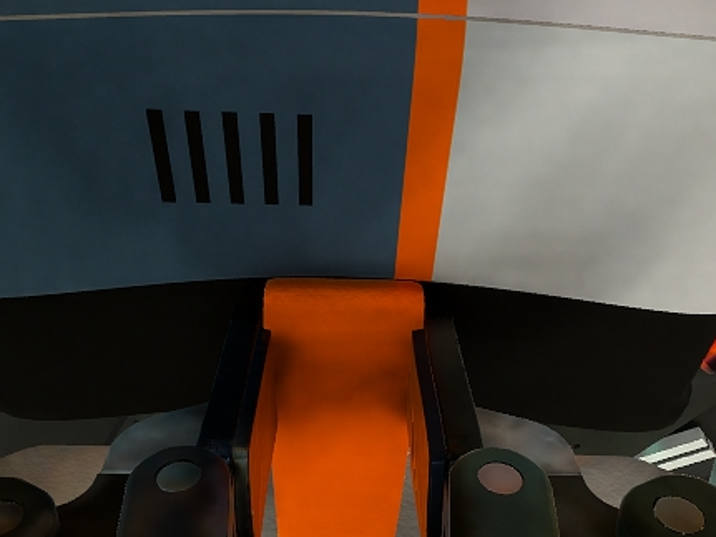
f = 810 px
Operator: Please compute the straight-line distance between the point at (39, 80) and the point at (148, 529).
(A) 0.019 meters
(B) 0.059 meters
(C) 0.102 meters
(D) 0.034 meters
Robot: B
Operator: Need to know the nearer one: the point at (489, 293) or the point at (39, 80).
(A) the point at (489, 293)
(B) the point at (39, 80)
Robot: B
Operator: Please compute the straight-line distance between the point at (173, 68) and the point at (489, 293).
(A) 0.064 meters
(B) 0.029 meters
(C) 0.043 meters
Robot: A
